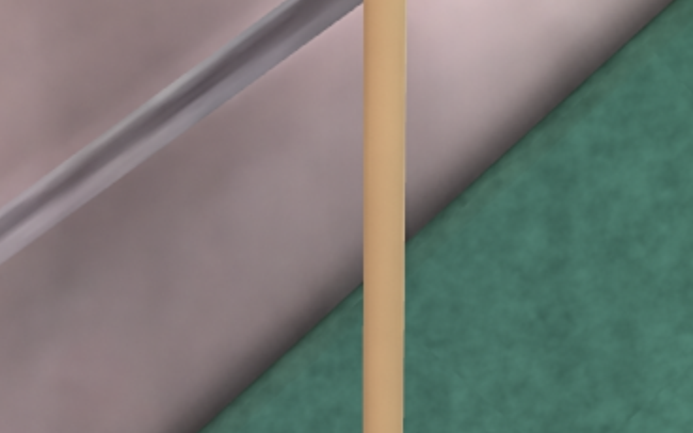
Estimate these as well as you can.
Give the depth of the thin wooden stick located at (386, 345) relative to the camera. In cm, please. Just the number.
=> 8.3
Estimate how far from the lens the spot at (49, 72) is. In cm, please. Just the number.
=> 14.6
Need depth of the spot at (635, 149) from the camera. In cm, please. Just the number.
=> 14.1
